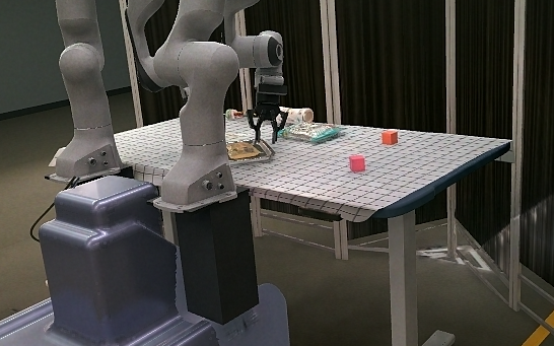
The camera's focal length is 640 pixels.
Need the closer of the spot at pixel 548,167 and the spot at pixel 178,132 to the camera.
the spot at pixel 548,167
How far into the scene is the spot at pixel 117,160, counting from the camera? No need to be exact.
roughly 2.0 metres
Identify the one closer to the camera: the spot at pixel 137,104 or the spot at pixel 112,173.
the spot at pixel 112,173
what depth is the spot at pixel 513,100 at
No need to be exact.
roughly 2.2 metres
